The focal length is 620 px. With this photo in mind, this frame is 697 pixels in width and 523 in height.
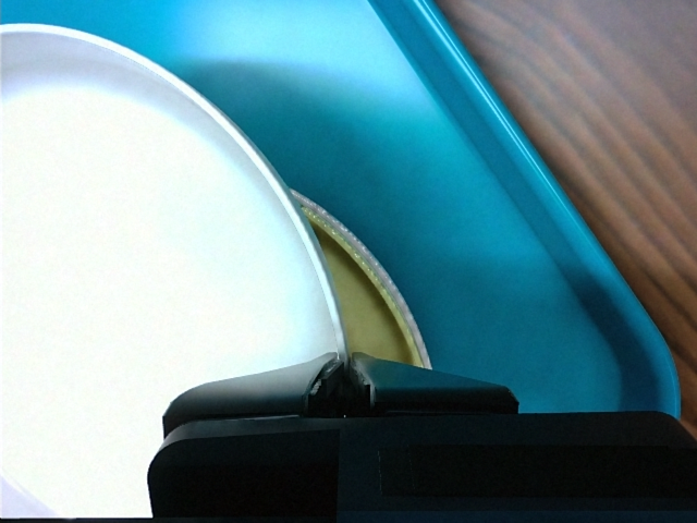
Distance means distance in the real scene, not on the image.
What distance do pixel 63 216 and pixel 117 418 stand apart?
0.07 metres

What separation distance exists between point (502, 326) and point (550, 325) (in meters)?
0.02

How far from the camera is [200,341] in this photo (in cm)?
18.7

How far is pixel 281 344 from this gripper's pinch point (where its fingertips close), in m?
0.03

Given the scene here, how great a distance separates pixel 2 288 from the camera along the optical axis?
0.21 metres

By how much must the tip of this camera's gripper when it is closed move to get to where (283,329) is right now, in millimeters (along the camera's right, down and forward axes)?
(-18, -12, 13)

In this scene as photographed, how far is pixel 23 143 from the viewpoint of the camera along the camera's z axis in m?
0.19

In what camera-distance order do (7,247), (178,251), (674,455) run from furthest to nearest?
(7,247) → (178,251) → (674,455)

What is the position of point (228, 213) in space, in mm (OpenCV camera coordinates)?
(-34, -14, 172)

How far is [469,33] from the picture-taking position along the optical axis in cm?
19.7

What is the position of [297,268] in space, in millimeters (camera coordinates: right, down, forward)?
(-14, 2, 169)

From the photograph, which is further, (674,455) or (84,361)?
(84,361)

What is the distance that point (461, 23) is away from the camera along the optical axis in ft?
0.65

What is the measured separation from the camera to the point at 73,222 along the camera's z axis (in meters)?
0.19

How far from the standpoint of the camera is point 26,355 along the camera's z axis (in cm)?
21.5

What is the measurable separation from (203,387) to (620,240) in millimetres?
154

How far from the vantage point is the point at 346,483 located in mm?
66

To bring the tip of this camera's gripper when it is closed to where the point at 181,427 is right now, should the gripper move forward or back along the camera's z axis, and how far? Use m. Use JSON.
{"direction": "back", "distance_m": 0.084}

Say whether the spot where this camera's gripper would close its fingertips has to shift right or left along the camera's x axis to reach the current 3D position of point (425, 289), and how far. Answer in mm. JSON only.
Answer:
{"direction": "right", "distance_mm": 28}

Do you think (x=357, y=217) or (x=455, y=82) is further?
(x=357, y=217)

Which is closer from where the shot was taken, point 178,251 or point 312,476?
point 312,476

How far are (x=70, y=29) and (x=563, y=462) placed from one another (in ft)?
0.48

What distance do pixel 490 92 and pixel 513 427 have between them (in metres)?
0.13

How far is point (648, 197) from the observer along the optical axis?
19.2 centimetres

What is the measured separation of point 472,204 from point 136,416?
0.434ft

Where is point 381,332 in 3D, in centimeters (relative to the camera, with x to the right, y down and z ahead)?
(1.2, 2.5, 21.7)

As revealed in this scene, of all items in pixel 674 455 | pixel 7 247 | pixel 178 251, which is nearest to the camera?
pixel 674 455
